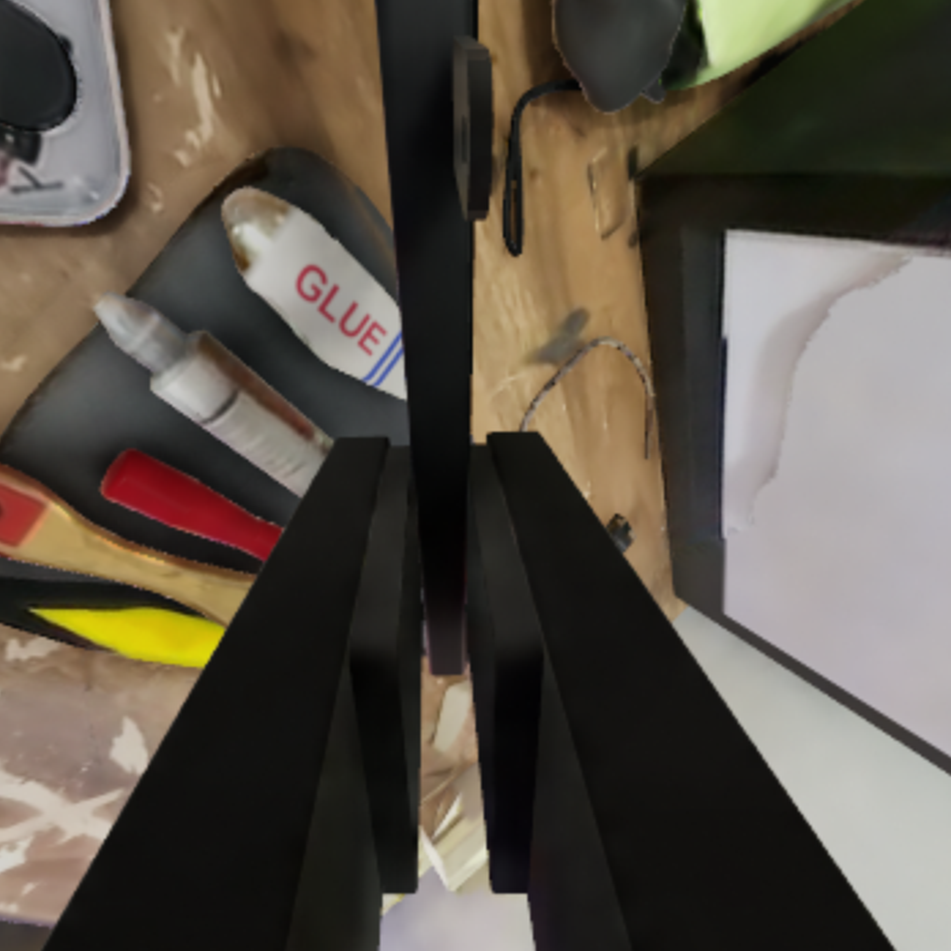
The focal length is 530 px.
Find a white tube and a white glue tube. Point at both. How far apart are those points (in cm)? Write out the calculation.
White tube: pixel (280, 430), depth ≈ 16.4 cm
White glue tube: pixel (263, 233), depth ≈ 14.9 cm
Difference in the image plane ≈ 5.4 cm
Depth difference = 16.4 - 14.9 = 1.5 cm
Total distance = sqrt(difference in the image plane^2 + depth difference^2) = sqrt(5.4^2 + 1.5^2) = 5.6 cm
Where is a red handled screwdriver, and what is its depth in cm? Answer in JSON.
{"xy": [203, 512], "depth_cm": 16.7}
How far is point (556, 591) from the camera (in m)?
0.036
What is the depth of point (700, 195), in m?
0.216
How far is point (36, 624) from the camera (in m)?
0.175
